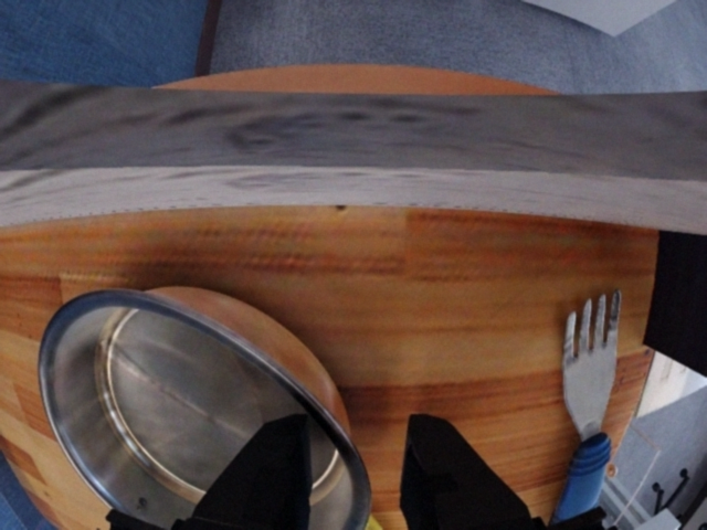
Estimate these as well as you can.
Please report the distance between the lens and the fork at (595, 380). -> The camera sees the fork at (595, 380) at a depth of 84 millimeters.
Please report the distance between the lens and pixel (324, 83). -> The camera sees pixel (324, 83) at a depth of 73 millimeters.
Please report the distance between the lens and pixel (567, 432). -> The camera sees pixel (567, 432) at a depth of 91 millimeters.
Please report the distance between the lens and pixel (201, 458). -> The camera sees pixel (201, 458) at a depth of 90 millimeters.
Please report the distance between the lens and pixel (549, 78). -> The camera sees pixel (549, 78) at a depth of 581 millimeters.
Please report the distance between the lens and pixel (336, 234). -> The camera sees pixel (336, 234) at a depth of 79 millimeters.
pixel (390, 151) further than 14 millimeters from cam
Return a boolean. -> True
For this image, determine the depth of pixel (527, 60). -> From the viewpoint of this photo, pixel (527, 60) is 575 millimeters away.
